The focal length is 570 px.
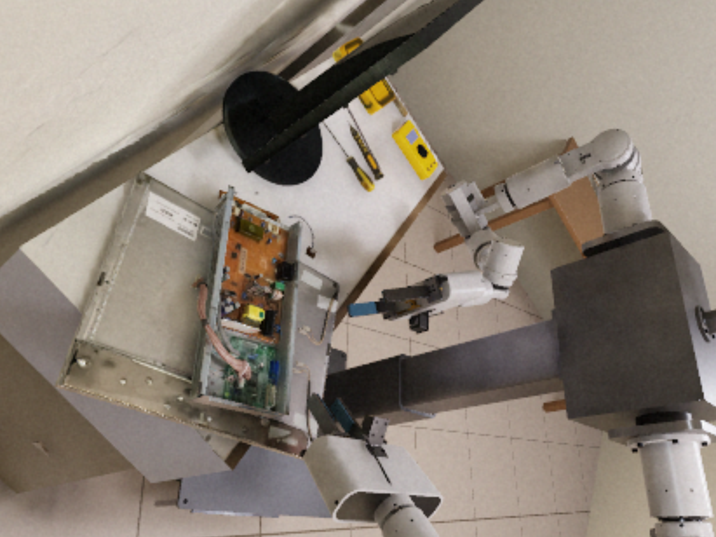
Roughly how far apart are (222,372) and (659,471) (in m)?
0.72

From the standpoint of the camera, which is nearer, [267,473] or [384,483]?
[384,483]

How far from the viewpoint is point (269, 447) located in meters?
0.79

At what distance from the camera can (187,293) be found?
2.546 ft

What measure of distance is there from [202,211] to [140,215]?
0.313 feet

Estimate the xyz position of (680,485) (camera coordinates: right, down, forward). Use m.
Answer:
(0.515, 0.347, 0.872)

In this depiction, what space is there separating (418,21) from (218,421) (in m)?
0.56

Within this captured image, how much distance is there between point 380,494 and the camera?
2.001ft

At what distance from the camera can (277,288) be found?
0.86 metres

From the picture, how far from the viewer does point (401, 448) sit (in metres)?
0.73

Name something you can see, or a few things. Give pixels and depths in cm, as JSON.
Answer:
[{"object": "black monitor", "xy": [276, 150], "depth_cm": 78.7}, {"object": "grey metal panel", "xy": [155, 269], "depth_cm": 75.5}, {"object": "yellow multimeter", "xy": [424, 161], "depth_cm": 128.8}]

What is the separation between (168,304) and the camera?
752mm

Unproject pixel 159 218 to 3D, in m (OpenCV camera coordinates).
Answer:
(-0.268, -0.067, 0.782)

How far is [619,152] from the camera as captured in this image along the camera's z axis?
1135 mm

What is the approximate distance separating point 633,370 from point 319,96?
68.4cm

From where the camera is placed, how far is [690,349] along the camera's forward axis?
0.89m

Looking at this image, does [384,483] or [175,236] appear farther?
[175,236]

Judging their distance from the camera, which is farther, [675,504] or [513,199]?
[513,199]
